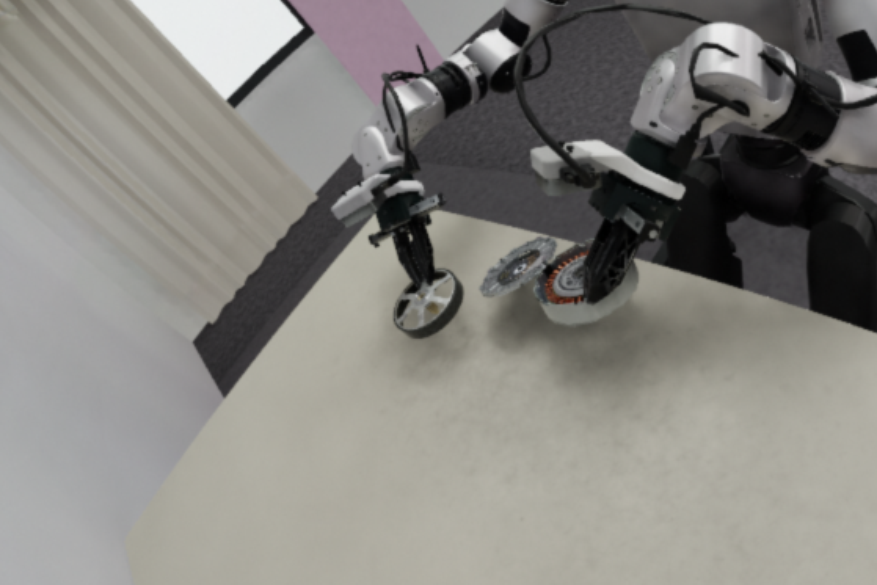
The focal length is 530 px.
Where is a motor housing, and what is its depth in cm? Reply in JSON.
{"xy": [553, 294], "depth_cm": 46.7}
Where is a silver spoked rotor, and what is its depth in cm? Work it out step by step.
Position in the image: (424, 297)
Edge pixels: (401, 331), (456, 276)
Size in pixels = √((456 - 401)² + (331 - 276)²) = 78 px
Actual size ≈ 8.3 cm
Distance = focal length × actual size / size in pixels = 530 × 8.3 / 78 = 56.4 cm
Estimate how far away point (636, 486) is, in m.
0.394
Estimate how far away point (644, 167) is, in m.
0.353
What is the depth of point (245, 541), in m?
0.602
